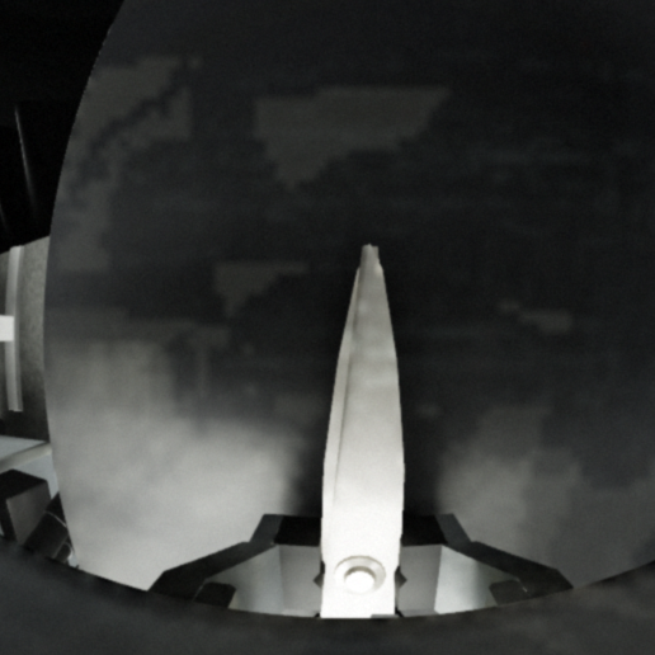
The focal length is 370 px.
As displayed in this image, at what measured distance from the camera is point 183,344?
0.094 m

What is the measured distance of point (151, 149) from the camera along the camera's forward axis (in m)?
0.096

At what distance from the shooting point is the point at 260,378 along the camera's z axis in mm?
92

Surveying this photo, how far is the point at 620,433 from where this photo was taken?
0.083 metres

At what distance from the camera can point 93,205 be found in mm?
98

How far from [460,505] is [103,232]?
13.0 centimetres

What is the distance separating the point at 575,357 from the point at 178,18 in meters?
0.178

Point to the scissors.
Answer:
(358, 495)

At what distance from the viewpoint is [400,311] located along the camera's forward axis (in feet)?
0.293

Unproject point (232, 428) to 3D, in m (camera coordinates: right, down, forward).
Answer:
(-0.025, 0.026, 0.092)

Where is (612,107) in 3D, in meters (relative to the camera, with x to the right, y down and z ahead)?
(0.096, -0.078, 0.084)

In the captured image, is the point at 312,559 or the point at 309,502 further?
the point at 309,502

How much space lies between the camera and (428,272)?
89mm

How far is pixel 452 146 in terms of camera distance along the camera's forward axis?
0.292 feet

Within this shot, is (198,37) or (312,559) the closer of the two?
(312,559)

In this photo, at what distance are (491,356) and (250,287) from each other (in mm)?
64

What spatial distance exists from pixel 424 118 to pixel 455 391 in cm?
7.5
